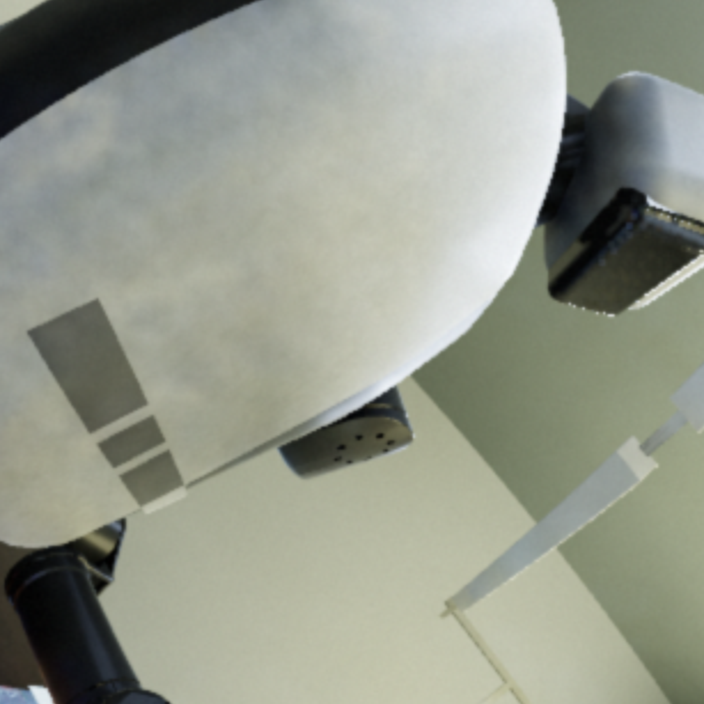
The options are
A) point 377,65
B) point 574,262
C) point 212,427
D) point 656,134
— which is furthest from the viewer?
point 574,262

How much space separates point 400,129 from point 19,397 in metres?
0.155

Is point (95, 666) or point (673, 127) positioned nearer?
point (673, 127)

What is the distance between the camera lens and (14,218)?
0.493 ft

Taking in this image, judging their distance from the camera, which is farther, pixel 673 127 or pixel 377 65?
pixel 673 127

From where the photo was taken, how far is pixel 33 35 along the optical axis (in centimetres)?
16.5

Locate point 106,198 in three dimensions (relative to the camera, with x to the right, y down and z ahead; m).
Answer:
(-0.069, -0.048, 0.160)

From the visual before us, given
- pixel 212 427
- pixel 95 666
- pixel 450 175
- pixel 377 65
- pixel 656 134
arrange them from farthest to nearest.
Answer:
1. pixel 95 666
2. pixel 656 134
3. pixel 212 427
4. pixel 450 175
5. pixel 377 65

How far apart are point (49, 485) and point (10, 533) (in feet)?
0.137

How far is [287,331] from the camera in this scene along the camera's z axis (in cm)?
22.5

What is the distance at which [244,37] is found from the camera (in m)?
0.167

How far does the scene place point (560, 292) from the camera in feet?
1.228

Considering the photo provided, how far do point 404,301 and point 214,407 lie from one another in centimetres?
9.2

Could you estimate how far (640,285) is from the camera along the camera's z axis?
0.333m

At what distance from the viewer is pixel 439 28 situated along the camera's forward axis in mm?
194

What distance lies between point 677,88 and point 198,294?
0.289 metres

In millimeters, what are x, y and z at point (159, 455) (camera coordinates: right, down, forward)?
(-80, 41, 232)

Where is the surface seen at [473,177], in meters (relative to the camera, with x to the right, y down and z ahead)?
(0.049, -0.072, 0.231)

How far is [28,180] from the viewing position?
150mm

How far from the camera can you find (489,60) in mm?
210

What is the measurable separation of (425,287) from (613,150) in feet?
0.459

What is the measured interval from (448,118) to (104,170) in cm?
12.1

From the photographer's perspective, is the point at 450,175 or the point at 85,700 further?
the point at 85,700
